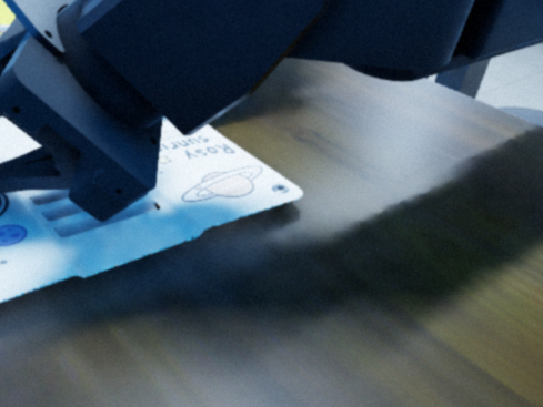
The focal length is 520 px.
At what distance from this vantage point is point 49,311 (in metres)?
0.219

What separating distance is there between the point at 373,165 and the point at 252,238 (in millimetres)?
131

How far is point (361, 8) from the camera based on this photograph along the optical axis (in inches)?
7.11

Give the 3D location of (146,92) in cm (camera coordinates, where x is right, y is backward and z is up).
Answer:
(-4.5, -18.4, 3.9)

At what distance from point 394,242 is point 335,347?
92 millimetres

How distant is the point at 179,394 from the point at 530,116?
53.49 inches

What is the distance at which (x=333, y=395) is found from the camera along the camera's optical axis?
206mm

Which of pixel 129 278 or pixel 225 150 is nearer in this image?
pixel 129 278

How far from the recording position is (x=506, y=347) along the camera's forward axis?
0.242 m

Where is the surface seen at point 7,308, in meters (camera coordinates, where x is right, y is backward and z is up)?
(-0.108, -0.216, -0.043)

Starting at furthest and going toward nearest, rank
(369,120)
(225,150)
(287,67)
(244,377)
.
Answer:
(287,67), (369,120), (225,150), (244,377)

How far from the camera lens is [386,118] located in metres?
0.448

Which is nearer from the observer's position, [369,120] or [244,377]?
[244,377]

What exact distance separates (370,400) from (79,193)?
0.138 metres

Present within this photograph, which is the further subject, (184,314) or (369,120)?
(369,120)

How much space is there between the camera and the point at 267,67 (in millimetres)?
182

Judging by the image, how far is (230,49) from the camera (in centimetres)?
17.6

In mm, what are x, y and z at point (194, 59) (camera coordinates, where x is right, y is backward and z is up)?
(-26, -177, 50)

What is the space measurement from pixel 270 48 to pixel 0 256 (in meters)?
0.142

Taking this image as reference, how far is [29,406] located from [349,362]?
0.122 metres

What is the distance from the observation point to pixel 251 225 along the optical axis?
0.949 ft

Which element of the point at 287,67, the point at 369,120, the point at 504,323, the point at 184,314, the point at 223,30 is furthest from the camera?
the point at 287,67

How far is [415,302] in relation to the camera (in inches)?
10.15
